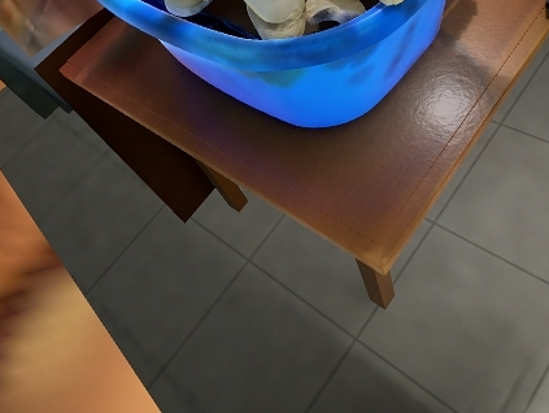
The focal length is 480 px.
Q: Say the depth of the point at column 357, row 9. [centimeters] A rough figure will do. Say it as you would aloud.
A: Fifty-three centimetres.
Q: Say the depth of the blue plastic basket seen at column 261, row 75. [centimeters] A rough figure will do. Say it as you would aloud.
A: Sixty-two centimetres.
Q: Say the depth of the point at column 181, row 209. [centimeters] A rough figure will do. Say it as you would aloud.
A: One hundred fifty-two centimetres.
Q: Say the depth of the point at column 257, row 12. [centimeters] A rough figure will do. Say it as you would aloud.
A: Fifty-five centimetres.
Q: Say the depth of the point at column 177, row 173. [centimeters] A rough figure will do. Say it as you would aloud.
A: One hundred forty-two centimetres.
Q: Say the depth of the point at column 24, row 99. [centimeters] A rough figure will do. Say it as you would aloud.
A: One hundred ninety-eight centimetres.
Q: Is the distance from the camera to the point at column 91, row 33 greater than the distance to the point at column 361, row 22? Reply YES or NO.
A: YES.
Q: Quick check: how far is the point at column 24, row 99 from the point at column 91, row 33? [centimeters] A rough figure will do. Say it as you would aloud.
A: One hundred nineteen centimetres.
